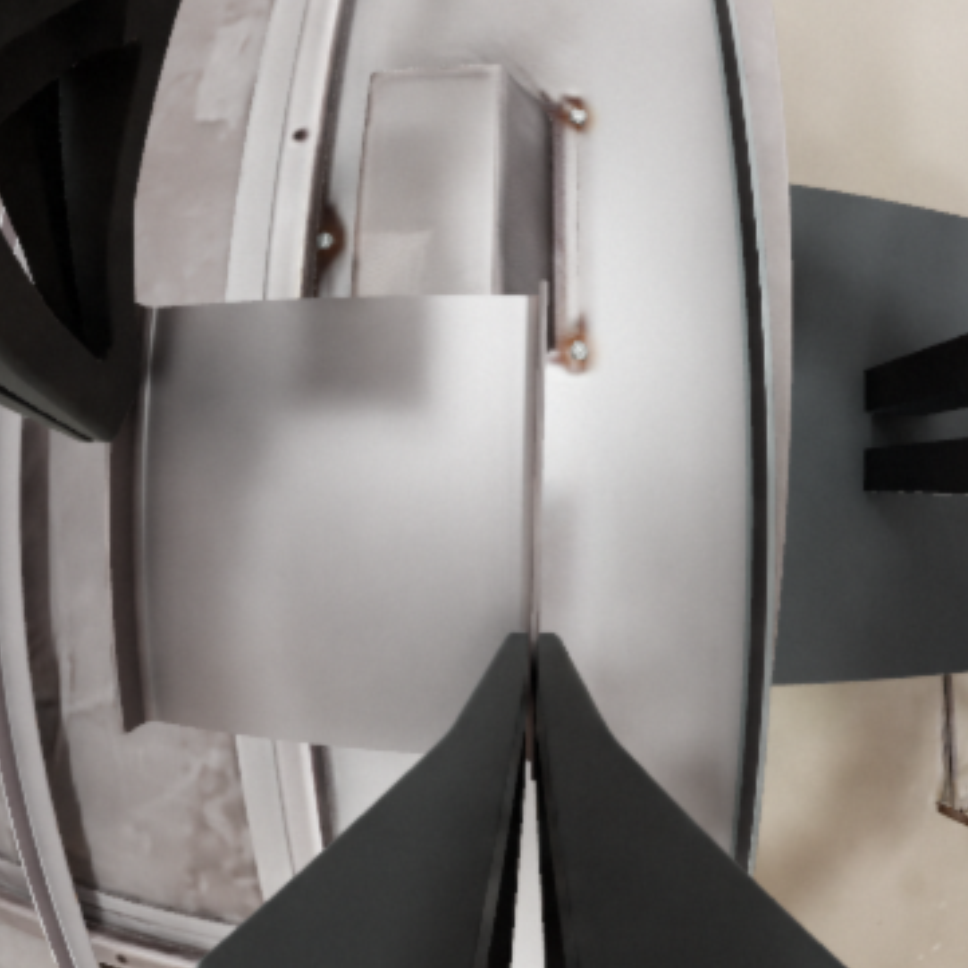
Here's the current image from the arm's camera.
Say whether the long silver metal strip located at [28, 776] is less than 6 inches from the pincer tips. No.
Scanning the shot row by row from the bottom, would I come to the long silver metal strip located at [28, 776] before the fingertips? Yes.
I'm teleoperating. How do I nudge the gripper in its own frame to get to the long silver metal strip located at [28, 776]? Left by 9.3 inches, down by 5.7 inches, forward by 1.8 inches.
